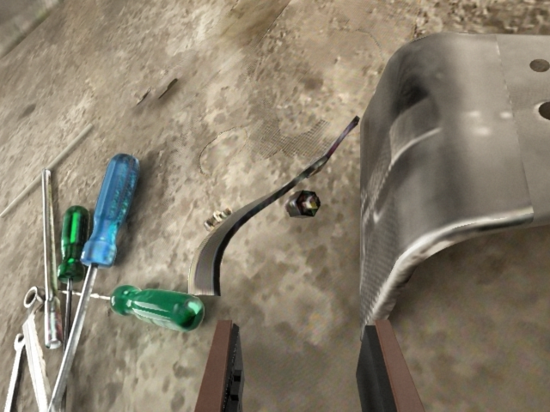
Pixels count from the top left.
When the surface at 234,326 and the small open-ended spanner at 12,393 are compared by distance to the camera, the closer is the surface at 234,326.
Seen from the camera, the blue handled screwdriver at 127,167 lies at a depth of 42.7 centimetres.
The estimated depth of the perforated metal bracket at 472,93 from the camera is 17.3 centimetres.
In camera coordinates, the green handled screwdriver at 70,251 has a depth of 42.1 centimetres.
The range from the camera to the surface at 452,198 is 15.5 centimetres.
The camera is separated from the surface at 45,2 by 31.1 centimetres.
